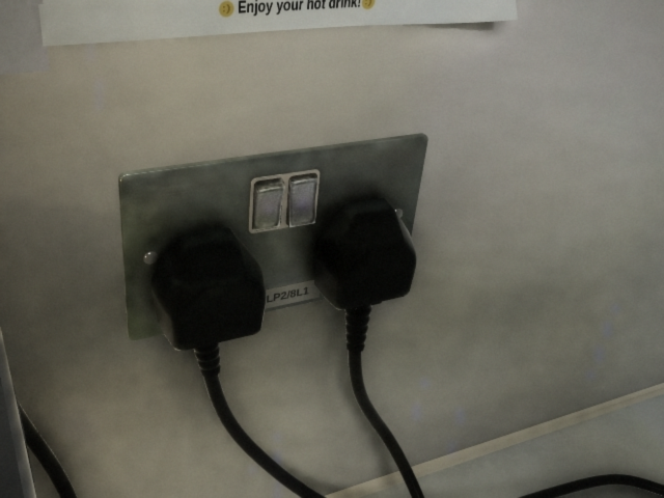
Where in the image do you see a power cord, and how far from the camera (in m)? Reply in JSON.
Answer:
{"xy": [243, 438], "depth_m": 0.399}

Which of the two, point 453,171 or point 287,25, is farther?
point 453,171

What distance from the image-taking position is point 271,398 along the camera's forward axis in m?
0.430

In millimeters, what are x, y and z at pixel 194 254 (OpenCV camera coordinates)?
(-57, 2, 337)

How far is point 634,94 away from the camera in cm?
43.1

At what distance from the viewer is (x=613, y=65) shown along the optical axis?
16.22 inches

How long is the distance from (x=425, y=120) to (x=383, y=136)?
0.074 ft

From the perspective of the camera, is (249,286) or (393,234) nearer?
(249,286)

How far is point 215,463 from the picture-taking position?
1.436ft

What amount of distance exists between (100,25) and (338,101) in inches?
4.21

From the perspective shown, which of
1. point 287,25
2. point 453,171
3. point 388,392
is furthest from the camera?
point 388,392

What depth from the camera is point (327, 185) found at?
36.6 centimetres

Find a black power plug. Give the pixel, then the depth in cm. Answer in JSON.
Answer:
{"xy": [213, 309], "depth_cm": 34.2}

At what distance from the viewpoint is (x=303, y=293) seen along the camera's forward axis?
0.395 metres

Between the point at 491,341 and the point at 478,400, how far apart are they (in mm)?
50

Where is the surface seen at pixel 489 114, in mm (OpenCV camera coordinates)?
(76, -65, 391)

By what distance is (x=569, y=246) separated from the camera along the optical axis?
1.562 feet

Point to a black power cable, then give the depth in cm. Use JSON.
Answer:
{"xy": [411, 486], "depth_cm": 45.7}

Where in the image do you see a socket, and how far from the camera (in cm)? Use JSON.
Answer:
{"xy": [157, 195], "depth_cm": 32.9}

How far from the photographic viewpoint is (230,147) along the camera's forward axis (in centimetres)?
33.6

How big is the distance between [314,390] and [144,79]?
0.207m
